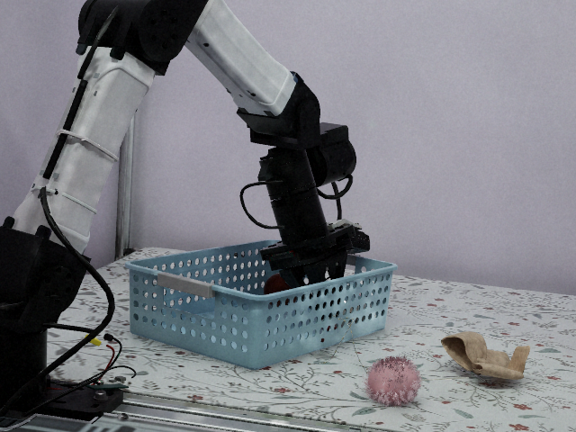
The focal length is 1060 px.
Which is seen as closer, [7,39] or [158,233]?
[7,39]

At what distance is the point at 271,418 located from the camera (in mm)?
1014

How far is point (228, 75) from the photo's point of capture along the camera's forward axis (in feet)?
3.747

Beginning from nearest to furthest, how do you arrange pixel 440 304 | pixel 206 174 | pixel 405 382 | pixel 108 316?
pixel 108 316 < pixel 405 382 < pixel 440 304 < pixel 206 174

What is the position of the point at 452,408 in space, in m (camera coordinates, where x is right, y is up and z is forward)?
(0.165, -0.193, 1.058)

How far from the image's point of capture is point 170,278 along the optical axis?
1.172m

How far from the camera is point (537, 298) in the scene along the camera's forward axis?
62.37 inches

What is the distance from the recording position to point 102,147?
39.47 inches

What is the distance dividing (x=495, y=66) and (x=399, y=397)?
748 millimetres

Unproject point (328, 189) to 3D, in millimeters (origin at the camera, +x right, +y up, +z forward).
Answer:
(65, 43, 1715)

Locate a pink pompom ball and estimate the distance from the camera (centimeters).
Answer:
(384, 383), 104.1 centimeters

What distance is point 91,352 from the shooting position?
1161 mm

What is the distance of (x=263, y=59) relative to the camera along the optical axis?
116.0cm

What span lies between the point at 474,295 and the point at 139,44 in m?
0.763

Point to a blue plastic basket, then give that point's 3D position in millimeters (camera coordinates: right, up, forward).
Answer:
(247,338), at (-43, -131, 1127)

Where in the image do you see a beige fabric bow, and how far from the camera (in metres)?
[467,344], 1.156 metres

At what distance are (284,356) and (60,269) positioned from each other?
11.92 inches

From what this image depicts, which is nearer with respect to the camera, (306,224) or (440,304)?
(306,224)

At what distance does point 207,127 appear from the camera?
1.745 metres

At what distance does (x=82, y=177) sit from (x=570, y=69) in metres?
0.892
